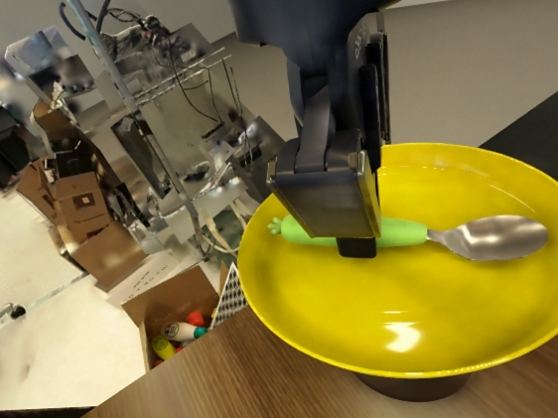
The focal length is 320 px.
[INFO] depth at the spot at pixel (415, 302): 17.4 cm.
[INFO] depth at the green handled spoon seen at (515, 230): 18.6 cm.
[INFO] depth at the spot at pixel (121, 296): 139.1 cm.
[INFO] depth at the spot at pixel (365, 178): 10.5 cm.
